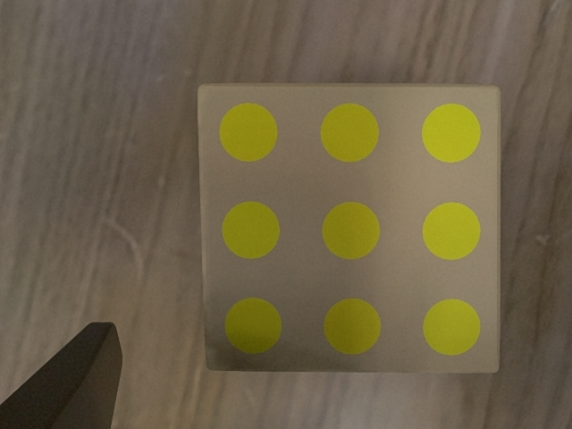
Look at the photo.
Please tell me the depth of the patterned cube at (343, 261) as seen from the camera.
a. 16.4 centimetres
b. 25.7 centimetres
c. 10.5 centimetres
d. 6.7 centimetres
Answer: c.
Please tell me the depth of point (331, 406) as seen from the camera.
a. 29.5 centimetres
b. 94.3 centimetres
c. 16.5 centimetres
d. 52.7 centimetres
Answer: c.
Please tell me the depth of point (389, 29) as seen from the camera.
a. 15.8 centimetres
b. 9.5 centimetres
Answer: a.
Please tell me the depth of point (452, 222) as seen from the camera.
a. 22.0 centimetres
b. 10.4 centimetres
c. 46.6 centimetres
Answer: b.
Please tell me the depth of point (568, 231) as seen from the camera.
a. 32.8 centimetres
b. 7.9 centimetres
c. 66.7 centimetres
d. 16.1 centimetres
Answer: d.
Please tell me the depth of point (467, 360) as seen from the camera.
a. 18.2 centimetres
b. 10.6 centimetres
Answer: b.
